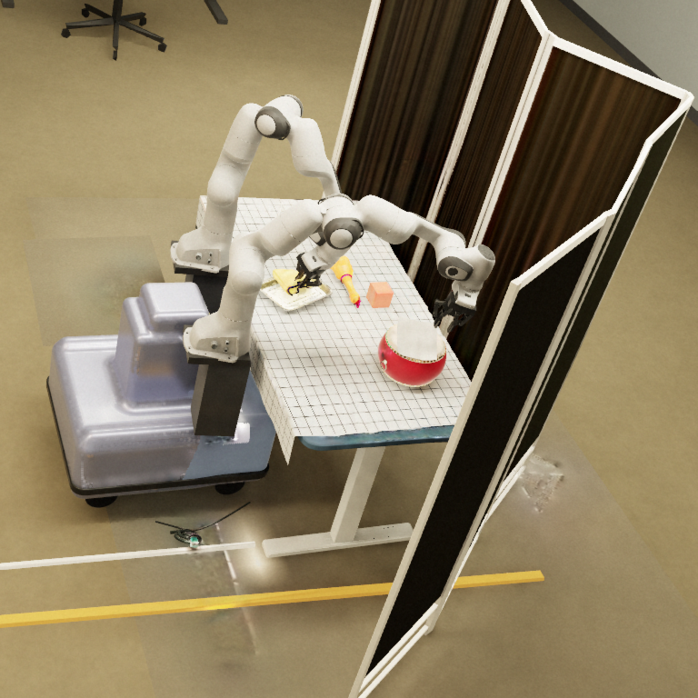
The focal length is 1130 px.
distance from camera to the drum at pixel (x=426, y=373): 12.4 feet
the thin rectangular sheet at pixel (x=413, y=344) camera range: 12.5 feet
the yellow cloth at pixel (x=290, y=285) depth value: 13.3 feet
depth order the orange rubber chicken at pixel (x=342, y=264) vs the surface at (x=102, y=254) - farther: The surface at (x=102, y=254)
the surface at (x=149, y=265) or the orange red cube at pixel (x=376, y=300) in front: The orange red cube at pixel (x=376, y=300)
